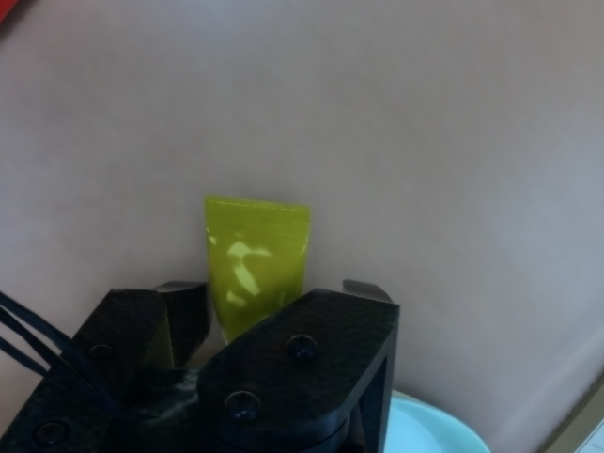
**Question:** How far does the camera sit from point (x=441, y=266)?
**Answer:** 0.150 m

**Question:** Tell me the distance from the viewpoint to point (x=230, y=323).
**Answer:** 0.092 m

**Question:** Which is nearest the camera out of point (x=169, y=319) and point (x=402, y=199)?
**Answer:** point (x=169, y=319)

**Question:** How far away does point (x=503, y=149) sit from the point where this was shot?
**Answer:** 0.142 m

